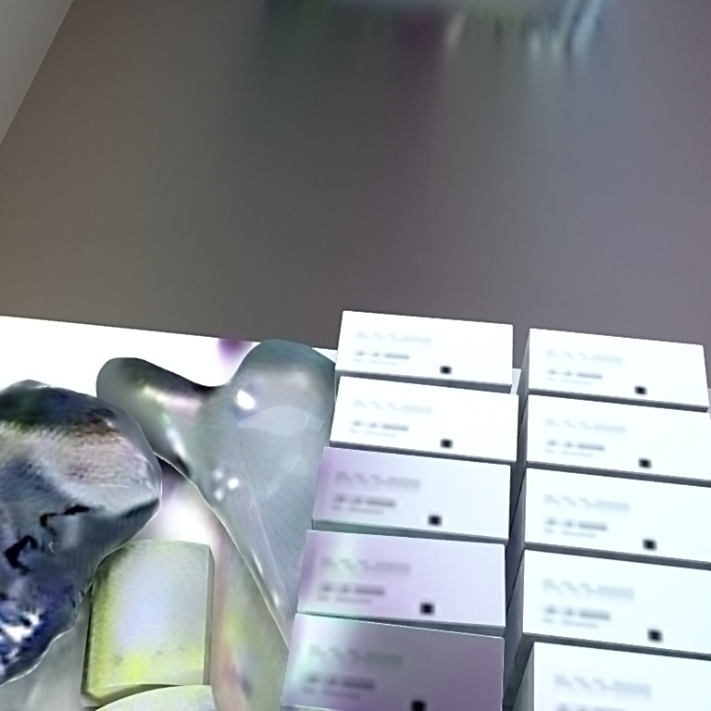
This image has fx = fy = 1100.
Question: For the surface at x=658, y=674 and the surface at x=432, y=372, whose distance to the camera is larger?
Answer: surface at x=432, y=372

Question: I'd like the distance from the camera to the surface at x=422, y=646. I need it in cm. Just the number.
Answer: 52.2

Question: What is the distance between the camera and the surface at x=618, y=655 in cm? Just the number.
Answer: 52.0

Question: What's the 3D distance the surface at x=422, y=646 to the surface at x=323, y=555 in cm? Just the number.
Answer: 6.8

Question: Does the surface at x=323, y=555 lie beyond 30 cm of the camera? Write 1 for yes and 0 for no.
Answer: 1

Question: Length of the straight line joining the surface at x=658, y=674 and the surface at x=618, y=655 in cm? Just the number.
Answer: 2.0

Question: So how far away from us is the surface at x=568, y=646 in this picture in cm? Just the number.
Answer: 52.3

